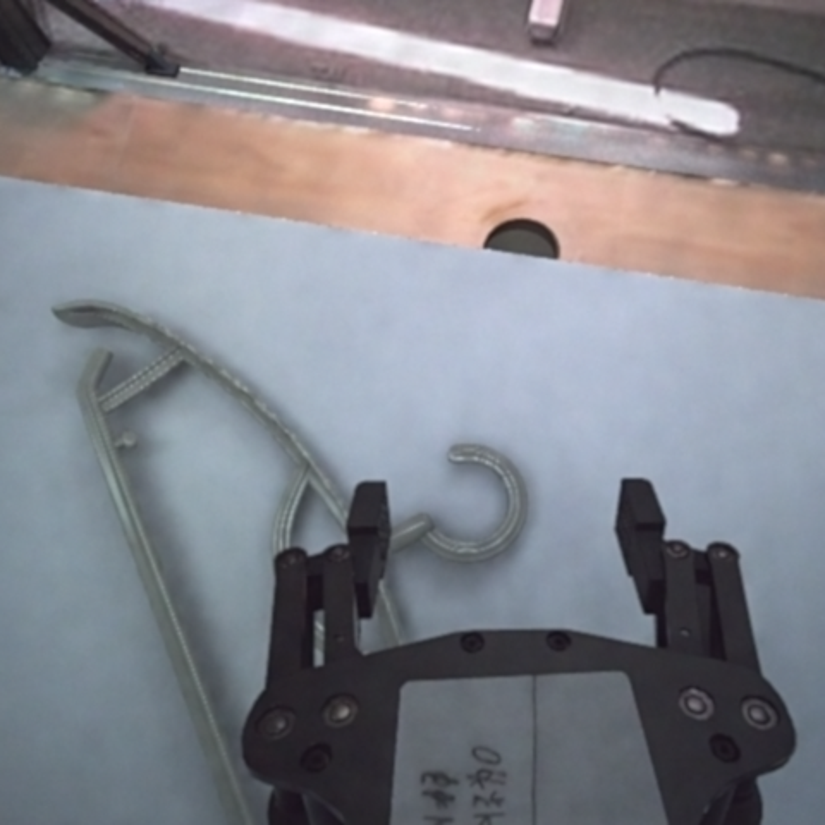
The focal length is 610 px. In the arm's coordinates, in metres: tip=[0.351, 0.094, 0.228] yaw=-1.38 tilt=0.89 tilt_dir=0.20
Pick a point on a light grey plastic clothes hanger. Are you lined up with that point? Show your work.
Light grey plastic clothes hanger: at (224, 762)
Going straight down, the gripper lands at: (497, 573)
Error right in the image: about -0.121 m
Error up in the image: about -0.079 m
Image right, in the arm's axes = (cos(yaw), sin(yaw)) = (cos(-1.38), sin(-1.38)) = (0.190, -0.982)
Image up, in the arm's axes = (-sin(yaw), cos(yaw)) = (0.982, 0.190)
Move = error right * image right + error up * image up = -0.121 * (0.190, -0.982) + (-0.079) * (0.982, 0.190) = (-0.101, 0.104) m
New position = tip + move = (0.351, 0.094) + (-0.101, 0.104) = (0.250, 0.198) m
Length of the move = sqrt((-0.101)^2 + 0.104^2) = 0.145 m
Lined up (within 0.02 m)? 0.145 >= 0.02, so no
